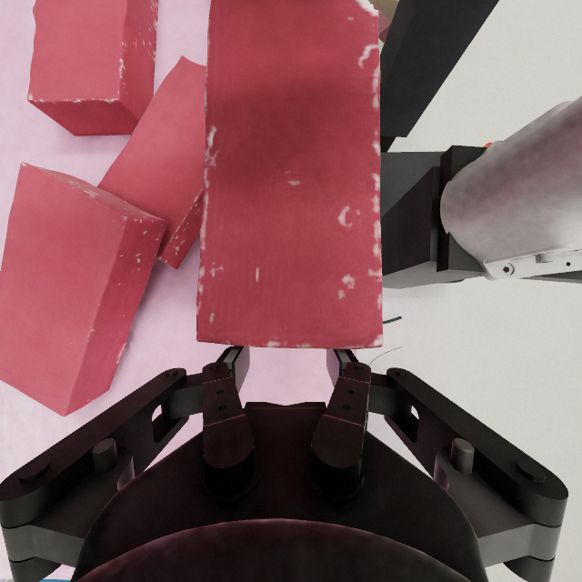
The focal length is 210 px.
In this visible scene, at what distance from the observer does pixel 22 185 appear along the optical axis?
0.195m

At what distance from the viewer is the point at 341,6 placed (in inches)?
5.59

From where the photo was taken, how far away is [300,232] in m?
0.129

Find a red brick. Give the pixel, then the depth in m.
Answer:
[298,237], 0.129 m

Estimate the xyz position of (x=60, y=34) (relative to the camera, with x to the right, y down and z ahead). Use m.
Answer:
(-0.287, -0.319, 0.260)

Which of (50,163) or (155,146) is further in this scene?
(50,163)

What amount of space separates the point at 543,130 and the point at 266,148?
248 mm

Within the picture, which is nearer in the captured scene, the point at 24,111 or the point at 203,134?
the point at 203,134

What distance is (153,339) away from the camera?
11.36 inches

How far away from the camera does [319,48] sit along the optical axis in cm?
13.9

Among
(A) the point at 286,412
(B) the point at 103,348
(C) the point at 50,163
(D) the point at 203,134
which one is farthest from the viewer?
(C) the point at 50,163

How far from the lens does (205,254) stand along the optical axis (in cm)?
12.9

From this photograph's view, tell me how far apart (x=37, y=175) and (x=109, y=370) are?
8.58 inches

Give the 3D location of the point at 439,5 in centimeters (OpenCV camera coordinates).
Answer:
(27.7, -53.2, 39.1)

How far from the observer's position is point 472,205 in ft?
0.796

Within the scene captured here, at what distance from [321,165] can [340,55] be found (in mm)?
78

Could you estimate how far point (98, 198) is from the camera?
0.642 feet

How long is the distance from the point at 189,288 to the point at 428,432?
295mm
